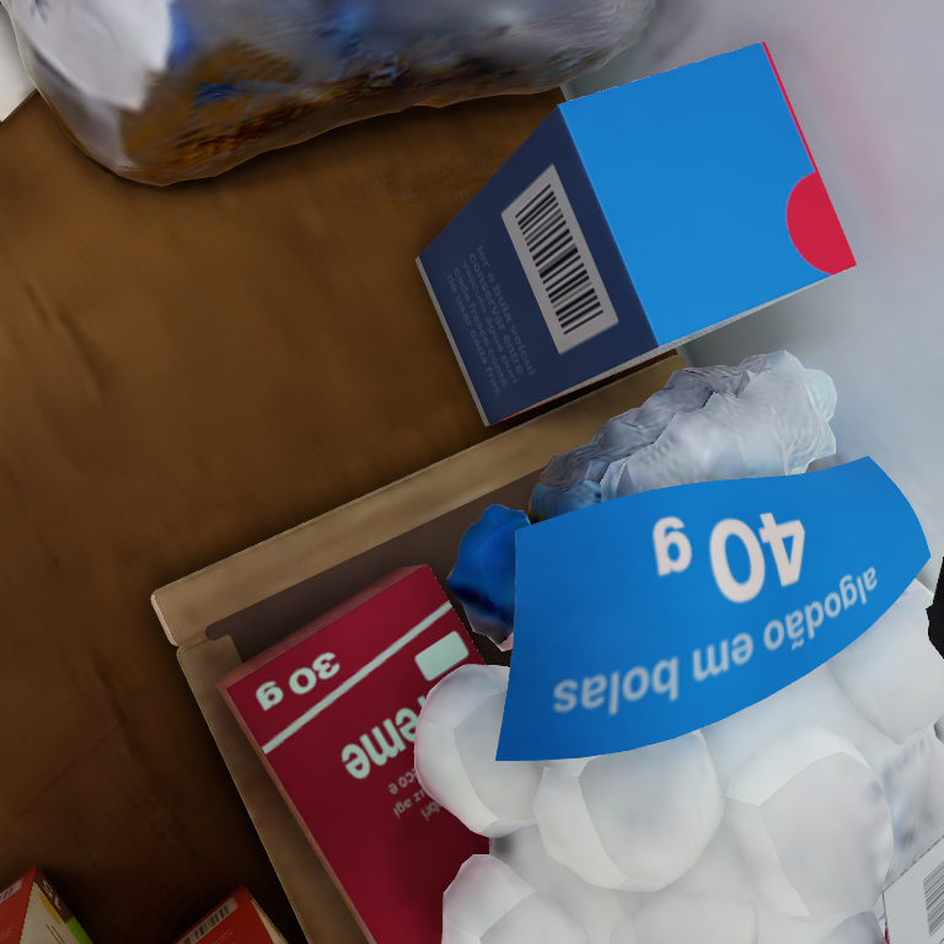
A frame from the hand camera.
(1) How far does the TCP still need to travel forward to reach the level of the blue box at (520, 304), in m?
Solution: approximately 0.167m
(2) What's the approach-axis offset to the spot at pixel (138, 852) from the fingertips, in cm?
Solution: approximately 12.7cm
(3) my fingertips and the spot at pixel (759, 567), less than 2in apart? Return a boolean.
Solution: false
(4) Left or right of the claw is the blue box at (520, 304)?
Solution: right
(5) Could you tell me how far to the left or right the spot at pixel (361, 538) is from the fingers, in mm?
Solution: 26mm to the left
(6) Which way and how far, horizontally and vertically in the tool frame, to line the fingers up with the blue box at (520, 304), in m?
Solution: 0.014m to the right; 0.022m down
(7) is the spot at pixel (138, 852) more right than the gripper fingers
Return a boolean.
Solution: false
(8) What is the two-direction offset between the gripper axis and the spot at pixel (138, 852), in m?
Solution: 0.078m to the left; 0.147m down
